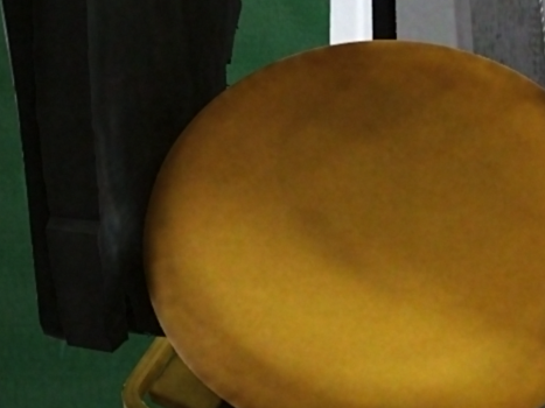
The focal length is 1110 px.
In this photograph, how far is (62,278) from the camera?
0.266 feet

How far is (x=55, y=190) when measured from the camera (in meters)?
0.079

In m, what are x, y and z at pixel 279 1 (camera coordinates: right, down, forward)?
(0.002, -0.060, 0.329)

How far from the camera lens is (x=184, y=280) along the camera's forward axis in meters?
0.079

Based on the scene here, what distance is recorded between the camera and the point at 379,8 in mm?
611

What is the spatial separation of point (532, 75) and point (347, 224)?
43.1 centimetres

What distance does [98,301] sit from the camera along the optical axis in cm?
8.1

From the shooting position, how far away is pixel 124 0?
8.0 cm

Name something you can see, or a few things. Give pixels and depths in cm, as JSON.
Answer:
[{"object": "yellow button", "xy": [416, 350], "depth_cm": 7.4}]

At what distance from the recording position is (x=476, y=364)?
73mm

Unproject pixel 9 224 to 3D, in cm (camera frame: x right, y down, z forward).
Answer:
(-4.8, 0.4, 21.0)

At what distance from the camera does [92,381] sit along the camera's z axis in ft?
0.722
